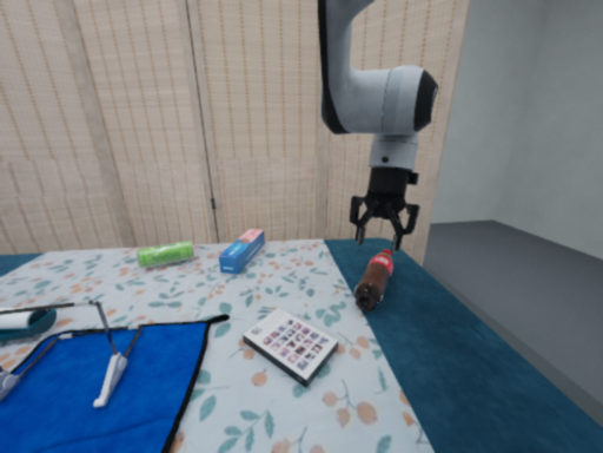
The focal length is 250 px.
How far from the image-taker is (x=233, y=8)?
0.811 metres

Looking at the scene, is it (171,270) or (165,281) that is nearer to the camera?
(165,281)

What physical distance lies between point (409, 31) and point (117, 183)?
122.1 centimetres

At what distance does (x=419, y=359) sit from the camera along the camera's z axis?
0.413 m

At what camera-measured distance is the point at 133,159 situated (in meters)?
1.018

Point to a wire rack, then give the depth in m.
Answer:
(121, 363), 0.377 m

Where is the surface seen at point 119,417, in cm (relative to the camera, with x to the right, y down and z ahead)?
(-23.8, 24.9, 32.1)

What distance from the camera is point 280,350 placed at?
0.406 m

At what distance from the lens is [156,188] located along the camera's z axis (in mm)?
1042

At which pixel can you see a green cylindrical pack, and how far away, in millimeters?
(163, 251), 690 millimeters

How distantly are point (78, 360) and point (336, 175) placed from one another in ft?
2.946

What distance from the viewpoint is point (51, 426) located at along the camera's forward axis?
12.27 inches

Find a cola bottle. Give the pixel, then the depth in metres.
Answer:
(363, 299), 0.517 metres

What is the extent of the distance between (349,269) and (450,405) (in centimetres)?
37.8

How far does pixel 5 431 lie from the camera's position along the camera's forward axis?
30.7cm

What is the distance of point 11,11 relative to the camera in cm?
80.0

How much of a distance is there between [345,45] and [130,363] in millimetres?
572

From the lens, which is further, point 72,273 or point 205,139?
point 205,139

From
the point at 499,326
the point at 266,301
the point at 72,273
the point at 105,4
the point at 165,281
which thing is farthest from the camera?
the point at 499,326

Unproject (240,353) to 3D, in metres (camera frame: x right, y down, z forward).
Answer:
(-0.104, 0.217, 0.422)
